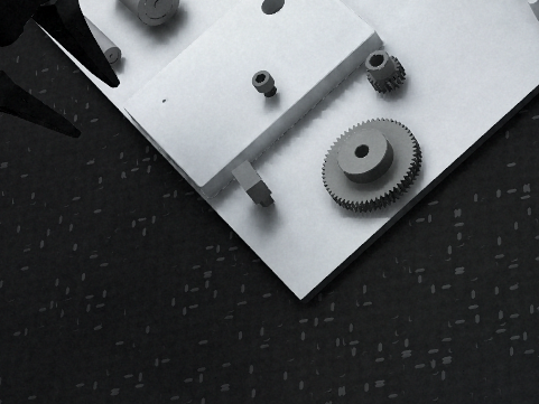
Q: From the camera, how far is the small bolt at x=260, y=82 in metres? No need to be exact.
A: About 1.4 m.
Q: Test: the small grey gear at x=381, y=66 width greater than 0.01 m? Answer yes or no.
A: Yes.
